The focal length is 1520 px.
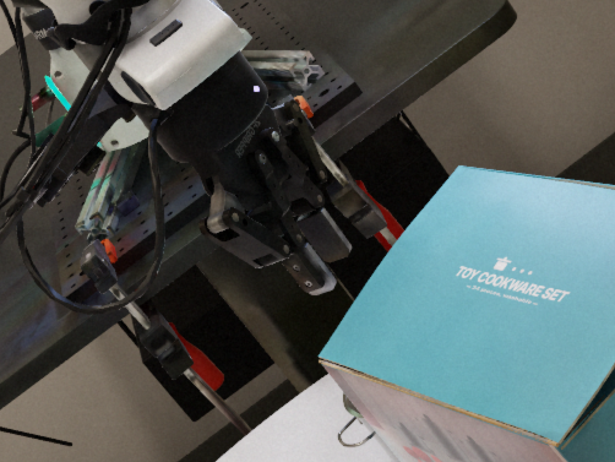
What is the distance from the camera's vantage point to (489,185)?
2.931ft

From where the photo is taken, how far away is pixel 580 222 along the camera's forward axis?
2.643 feet

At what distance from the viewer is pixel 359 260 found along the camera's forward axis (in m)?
1.876

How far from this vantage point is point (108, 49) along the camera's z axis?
872 mm

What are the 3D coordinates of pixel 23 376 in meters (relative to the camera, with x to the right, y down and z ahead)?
(-0.231, 0.119, 1.242)

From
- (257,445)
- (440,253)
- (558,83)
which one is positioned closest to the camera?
(440,253)

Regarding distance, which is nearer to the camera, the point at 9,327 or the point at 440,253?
the point at 440,253

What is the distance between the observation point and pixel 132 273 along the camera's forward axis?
1.254m

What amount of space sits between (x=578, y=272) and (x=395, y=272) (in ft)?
0.485

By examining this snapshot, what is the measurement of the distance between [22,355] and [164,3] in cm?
47.2

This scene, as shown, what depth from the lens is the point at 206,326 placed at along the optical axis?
186.2 cm

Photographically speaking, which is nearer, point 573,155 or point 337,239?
point 337,239

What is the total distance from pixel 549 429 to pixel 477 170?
242 millimetres

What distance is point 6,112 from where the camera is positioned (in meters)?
2.009

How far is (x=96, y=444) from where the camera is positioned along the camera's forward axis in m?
2.636

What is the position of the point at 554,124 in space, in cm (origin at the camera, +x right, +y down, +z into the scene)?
(43.1, -18.6, 263.9)

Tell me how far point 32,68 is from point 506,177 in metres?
1.356

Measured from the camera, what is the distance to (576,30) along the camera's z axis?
8.505 feet

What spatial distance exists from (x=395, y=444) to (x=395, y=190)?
0.960m

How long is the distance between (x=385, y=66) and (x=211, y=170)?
1.282 feet

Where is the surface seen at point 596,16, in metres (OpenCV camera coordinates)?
(0.496, -0.368, 2.593)

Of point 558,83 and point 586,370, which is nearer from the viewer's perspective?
point 586,370

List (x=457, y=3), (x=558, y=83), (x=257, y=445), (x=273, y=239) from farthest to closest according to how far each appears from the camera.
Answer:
(x=558, y=83) > (x=457, y=3) > (x=257, y=445) > (x=273, y=239)
